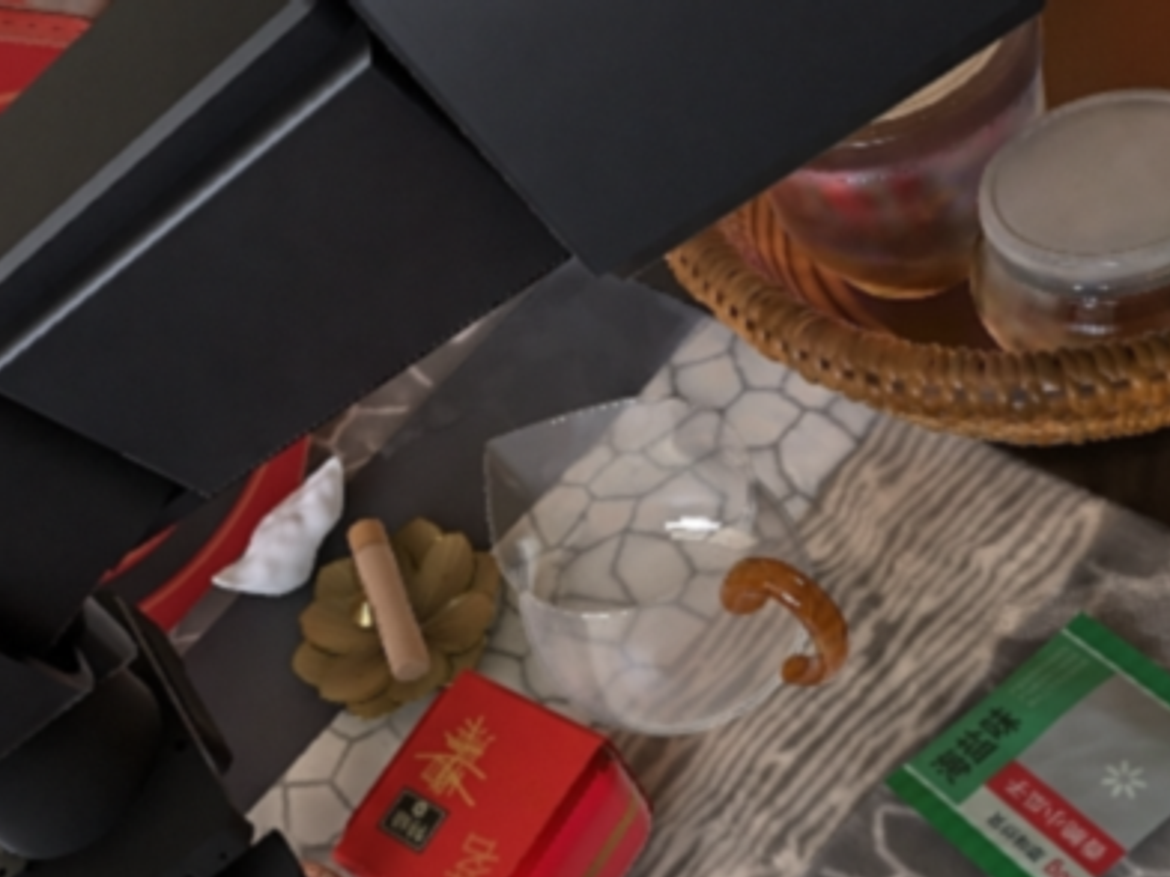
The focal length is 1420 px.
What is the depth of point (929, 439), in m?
0.519
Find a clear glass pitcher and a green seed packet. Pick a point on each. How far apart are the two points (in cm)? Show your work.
Clear glass pitcher: pixel (720, 577), depth: about 43.0 cm
Green seed packet: pixel (1105, 774), depth: about 42.4 cm
Offset in the image plane: about 12.8 cm
Depth offset = 43.0 - 42.4 = 0.6 cm
Distance = sqrt(offset in the image plane^2 + depth offset^2) = sqrt(12.8^2 + 0.6^2) = 12.8 cm
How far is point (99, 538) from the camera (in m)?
0.310
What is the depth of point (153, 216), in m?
0.240
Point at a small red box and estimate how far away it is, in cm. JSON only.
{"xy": [544, 818], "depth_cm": 43.5}
